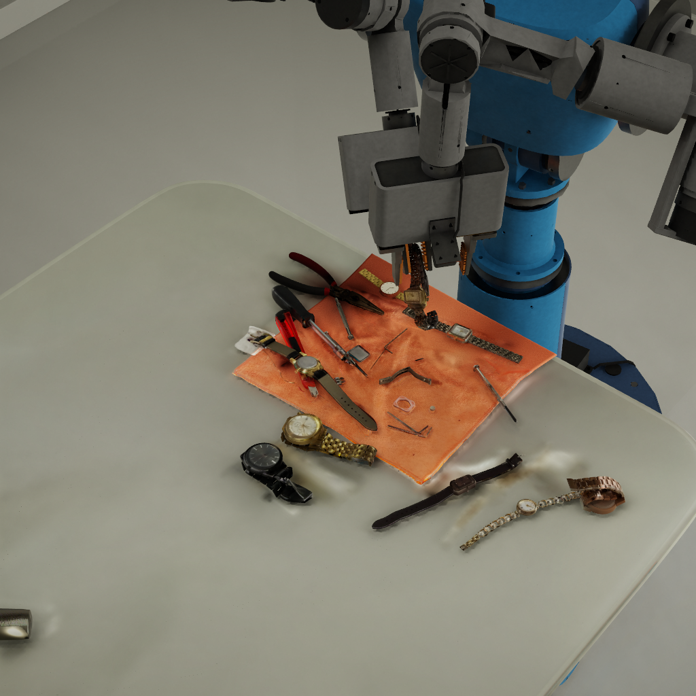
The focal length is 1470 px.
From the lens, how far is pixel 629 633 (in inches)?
96.77

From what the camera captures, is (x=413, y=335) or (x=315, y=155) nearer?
(x=413, y=335)

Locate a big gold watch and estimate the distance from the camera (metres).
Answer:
[301, 429], 1.722 metres

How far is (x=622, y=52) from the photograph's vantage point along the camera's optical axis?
1.402 metres

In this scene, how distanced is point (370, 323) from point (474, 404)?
0.188 meters

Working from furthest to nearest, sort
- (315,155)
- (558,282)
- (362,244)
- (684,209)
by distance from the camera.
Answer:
1. (315,155)
2. (362,244)
3. (558,282)
4. (684,209)

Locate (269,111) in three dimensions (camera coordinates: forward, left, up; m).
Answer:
(3.495, 0.186, 0.562)

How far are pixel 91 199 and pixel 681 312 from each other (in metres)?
1.301

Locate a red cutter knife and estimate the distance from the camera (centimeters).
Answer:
(290, 336), 185.0 centimeters

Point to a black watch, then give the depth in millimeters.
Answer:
[266,463], 1689 millimeters

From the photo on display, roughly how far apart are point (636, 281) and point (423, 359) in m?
1.345

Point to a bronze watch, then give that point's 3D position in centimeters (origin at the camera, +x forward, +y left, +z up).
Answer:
(610, 497), at (165.6, -29.5, -16.8)

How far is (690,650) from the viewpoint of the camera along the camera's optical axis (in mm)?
2434

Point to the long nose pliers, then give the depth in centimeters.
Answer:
[352,298], 190.2 centimeters

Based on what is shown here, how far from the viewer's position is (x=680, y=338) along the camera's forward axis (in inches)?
116.11

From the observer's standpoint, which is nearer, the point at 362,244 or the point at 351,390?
the point at 351,390

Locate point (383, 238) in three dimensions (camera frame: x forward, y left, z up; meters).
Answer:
(1.522, -0.037, 0.113)

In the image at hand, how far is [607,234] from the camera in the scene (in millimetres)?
3173

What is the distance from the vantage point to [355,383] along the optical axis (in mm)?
1802

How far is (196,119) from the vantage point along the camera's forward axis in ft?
11.392

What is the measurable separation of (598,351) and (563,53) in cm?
119.0

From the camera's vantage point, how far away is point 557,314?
7.020 ft

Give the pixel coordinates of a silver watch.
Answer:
(455,329)
